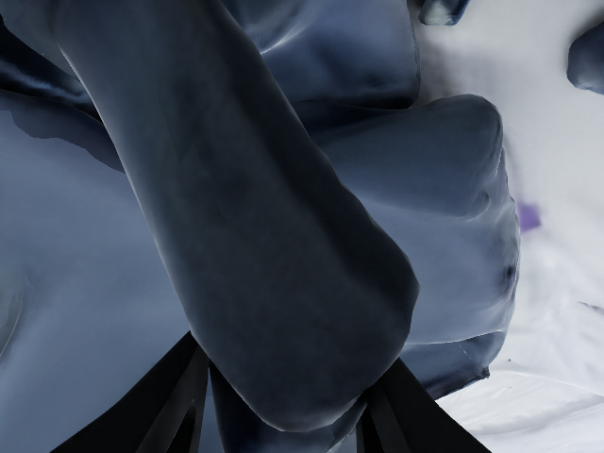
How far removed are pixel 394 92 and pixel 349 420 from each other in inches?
13.49

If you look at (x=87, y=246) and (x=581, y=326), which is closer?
(x=87, y=246)

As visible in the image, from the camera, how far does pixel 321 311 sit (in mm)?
64

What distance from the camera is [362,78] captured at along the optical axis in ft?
1.244

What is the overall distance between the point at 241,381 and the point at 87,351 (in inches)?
13.60

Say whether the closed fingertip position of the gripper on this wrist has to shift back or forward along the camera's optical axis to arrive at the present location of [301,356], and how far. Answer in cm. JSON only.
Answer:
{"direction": "back", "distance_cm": 5.0}

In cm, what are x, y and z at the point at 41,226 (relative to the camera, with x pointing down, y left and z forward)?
(0.0, 15.2, 30.7)

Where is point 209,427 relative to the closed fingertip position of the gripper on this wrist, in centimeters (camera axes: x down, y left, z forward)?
(14.9, 7.6, 34.5)

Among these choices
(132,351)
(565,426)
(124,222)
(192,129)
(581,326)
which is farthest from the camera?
(565,426)

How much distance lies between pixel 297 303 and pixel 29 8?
69 millimetres

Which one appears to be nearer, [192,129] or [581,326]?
[192,129]

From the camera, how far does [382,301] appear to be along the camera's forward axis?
0.217 ft

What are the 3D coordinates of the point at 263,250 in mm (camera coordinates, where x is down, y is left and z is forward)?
(3, 5, 64)

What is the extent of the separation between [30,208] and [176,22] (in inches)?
10.41

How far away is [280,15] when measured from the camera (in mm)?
253

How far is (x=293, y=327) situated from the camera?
6.4 cm

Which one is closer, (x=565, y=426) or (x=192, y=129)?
(x=192, y=129)

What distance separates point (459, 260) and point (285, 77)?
0.204 metres

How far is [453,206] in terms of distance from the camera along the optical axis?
1.202 ft

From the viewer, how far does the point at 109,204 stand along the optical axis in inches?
11.76

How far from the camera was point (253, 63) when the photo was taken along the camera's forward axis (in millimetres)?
70

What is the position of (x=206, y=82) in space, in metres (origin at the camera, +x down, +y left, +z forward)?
(-0.018, 0.012, 0.065)

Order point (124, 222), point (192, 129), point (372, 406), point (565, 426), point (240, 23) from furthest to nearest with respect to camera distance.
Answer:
point (565, 426), point (124, 222), point (240, 23), point (372, 406), point (192, 129)

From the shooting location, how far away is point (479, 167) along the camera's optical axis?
14.25 inches

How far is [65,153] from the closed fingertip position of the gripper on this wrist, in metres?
0.201

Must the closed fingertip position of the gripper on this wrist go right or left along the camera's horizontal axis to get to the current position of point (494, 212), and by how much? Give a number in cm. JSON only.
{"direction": "right", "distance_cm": 15.7}
